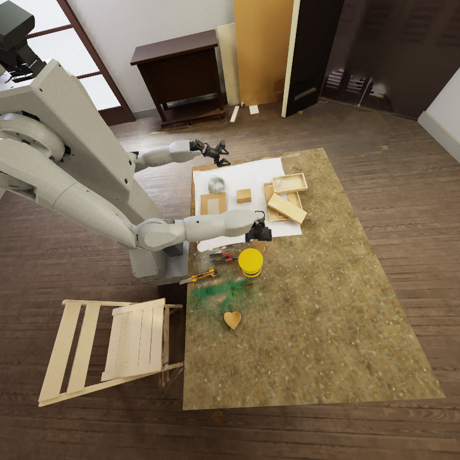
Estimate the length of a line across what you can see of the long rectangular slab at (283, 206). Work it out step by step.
Physical size: about 22.8 cm
Edges: (270, 198), (304, 218)
Apparent size = sqrt((304 - 270)^2 + (218 - 198)^2) = 39 px
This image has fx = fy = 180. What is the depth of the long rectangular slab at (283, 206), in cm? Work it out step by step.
Distance from the camera = focal length * physical size / apparent size = 180 * 22.8 / 39 = 105.2 cm
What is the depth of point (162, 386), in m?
1.412
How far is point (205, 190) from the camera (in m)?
1.280
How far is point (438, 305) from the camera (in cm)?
141.7
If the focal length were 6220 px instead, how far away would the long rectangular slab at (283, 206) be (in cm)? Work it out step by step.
Distance from the camera = focal length * physical size / apparent size = 6220 * 22.8 / 39 = 3636.3 cm
